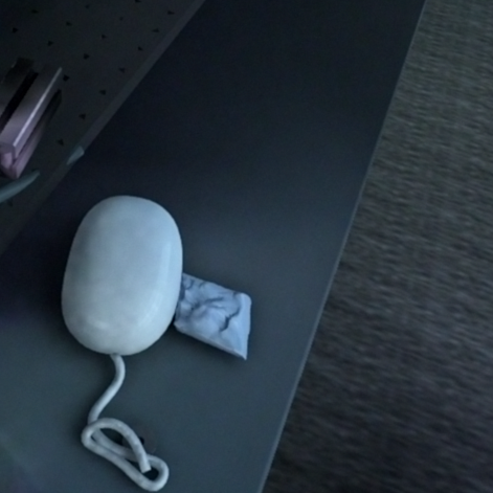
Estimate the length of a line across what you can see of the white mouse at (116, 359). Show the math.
Actual size ≈ 12.2 cm
Edge pixels: (110, 460), (127, 195)
Size in pixels = √((127 − 110)² + (460 − 195)²) = 266 px
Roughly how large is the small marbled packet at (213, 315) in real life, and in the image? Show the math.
Actual size ≈ 3.6 cm
Edge pixels: (178, 303), (250, 328)
Size in pixels = √((250 − 178)² + (328 − 303)²) = 76 px
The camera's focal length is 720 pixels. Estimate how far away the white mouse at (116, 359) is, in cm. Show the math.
Distance from the camera = focal length × actual size ÷ size in pixels = 720 × 12.2 ÷ 266 = 33.0 cm
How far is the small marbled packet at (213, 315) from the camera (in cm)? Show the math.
Distance from the camera = focal length × actual size ÷ size in pixels = 720 × 3.6 ÷ 76 = 34.1 cm
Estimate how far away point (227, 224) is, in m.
0.387
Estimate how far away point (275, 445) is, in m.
0.305
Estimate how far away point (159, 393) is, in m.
0.313
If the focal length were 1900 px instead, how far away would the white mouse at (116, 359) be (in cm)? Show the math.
Distance from the camera = focal length × actual size ÷ size in pixels = 1900 × 12.2 ÷ 266 = 87.1 cm
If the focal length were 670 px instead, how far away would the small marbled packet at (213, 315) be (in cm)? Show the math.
Distance from the camera = focal length × actual size ÷ size in pixels = 670 × 3.6 ÷ 76 = 31.7 cm
